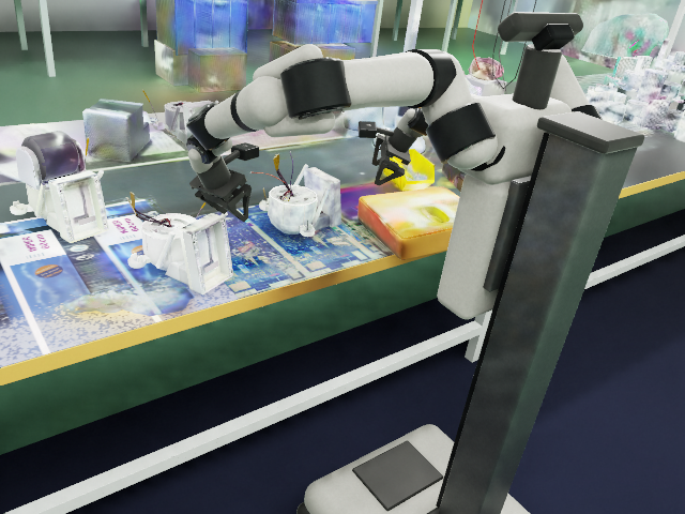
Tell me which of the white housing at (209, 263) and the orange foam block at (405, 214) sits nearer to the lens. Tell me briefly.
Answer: The white housing is nearer.
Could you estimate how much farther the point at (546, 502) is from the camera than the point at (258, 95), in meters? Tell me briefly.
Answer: 1.00 meters behind.
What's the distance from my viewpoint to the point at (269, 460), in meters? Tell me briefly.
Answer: Somewhere near 1.83 meters.
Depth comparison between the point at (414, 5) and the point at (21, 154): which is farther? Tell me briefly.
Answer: Farther: the point at (414, 5)
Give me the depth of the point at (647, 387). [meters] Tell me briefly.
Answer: Looks like 2.34 meters.
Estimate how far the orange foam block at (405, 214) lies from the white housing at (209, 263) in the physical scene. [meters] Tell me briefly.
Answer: Close to 0.53 meters.
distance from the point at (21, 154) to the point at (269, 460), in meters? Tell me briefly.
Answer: About 1.09 meters, straight-line.
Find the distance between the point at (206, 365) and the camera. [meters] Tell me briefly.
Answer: Roughly 2.17 meters.
